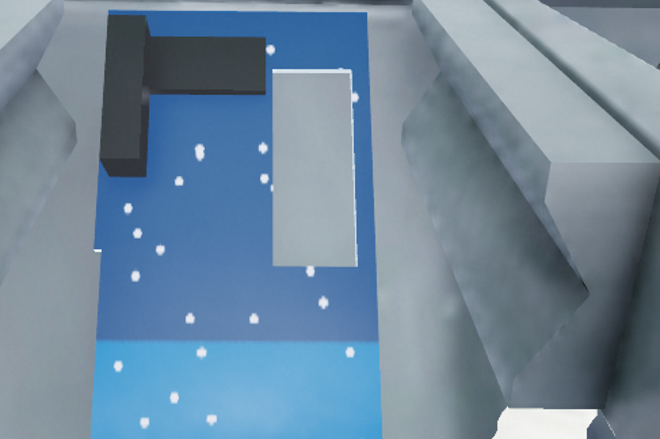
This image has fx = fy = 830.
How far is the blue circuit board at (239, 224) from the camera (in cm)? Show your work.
Physical size ~ 3.7 cm
Edges: (94, 224), (375, 224)
Size in pixels = 375 - 94 = 281 px
Distance from the camera = focal length * physical size / size in pixels = 830 * 3.7 / 281 = 10.9 cm
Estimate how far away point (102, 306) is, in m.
0.11
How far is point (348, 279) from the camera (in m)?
0.11
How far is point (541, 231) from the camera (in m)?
0.07
